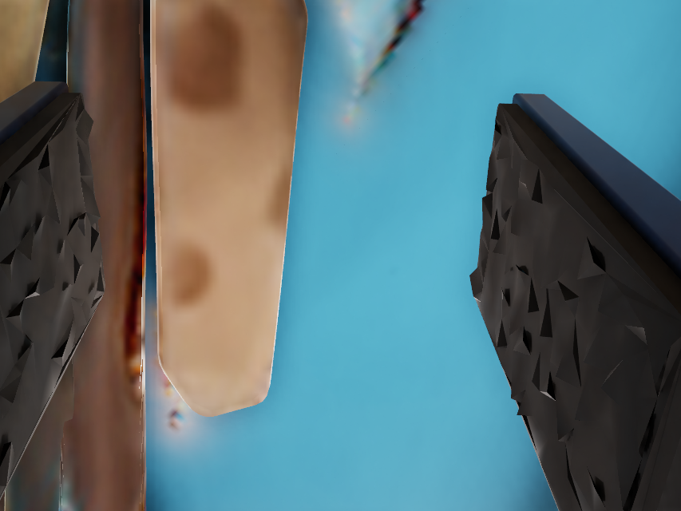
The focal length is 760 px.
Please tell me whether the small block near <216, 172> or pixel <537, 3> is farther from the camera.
pixel <537, 3>
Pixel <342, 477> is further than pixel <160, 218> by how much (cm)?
approximately 3.0 centimeters
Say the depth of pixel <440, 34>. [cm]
approximately 12.4 centimeters
